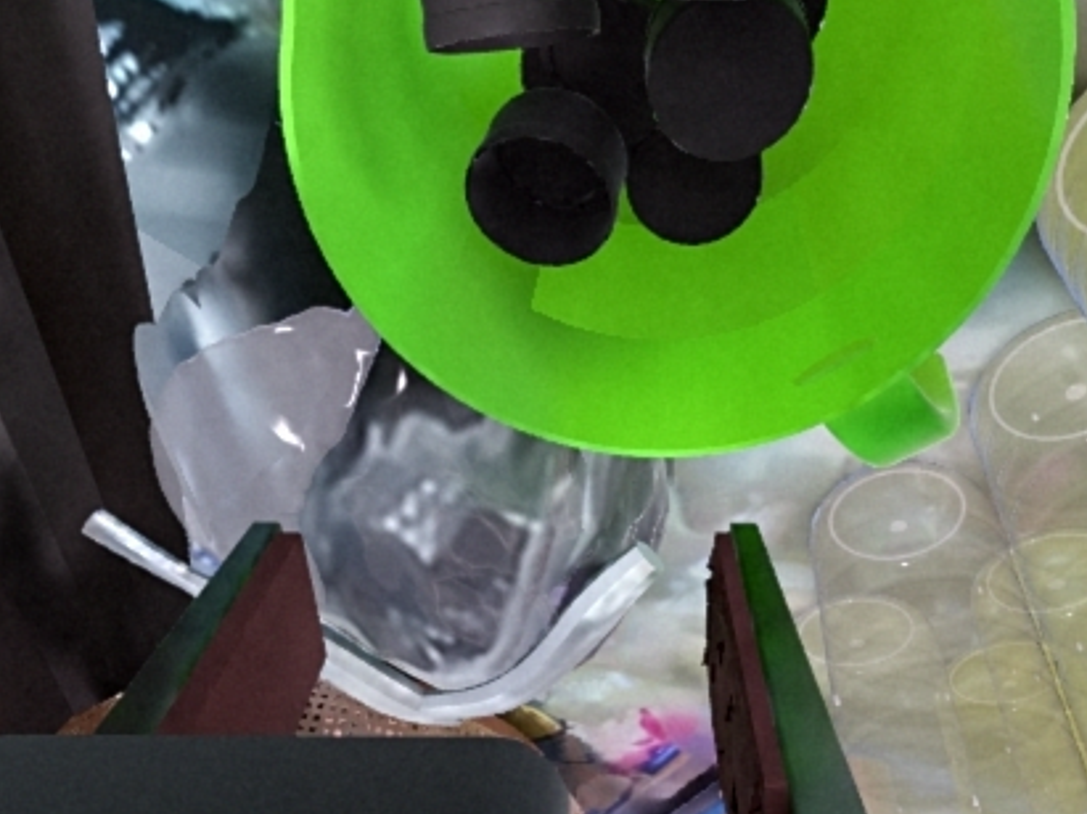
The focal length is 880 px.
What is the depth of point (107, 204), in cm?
68.4
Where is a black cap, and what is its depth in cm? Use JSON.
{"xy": [564, 191], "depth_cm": 20.6}
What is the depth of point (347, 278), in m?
0.155
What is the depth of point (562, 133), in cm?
17.6
